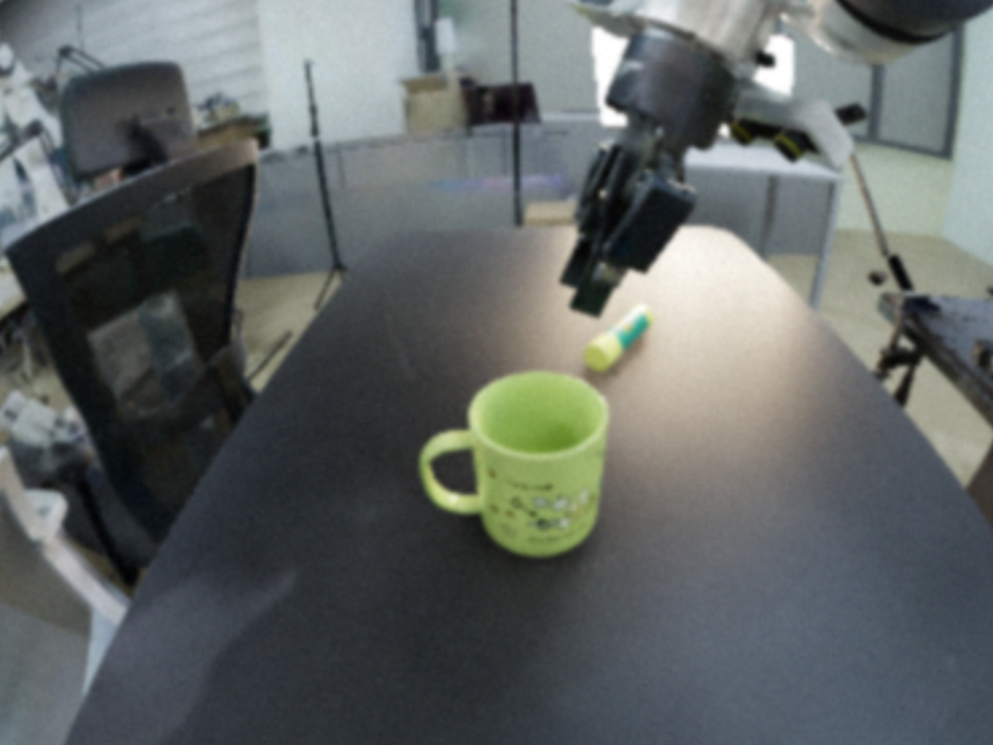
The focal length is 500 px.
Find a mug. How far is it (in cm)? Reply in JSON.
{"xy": [523, 463], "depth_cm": 27.1}
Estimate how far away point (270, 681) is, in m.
0.231
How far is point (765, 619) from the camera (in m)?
0.254
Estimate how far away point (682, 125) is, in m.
0.247
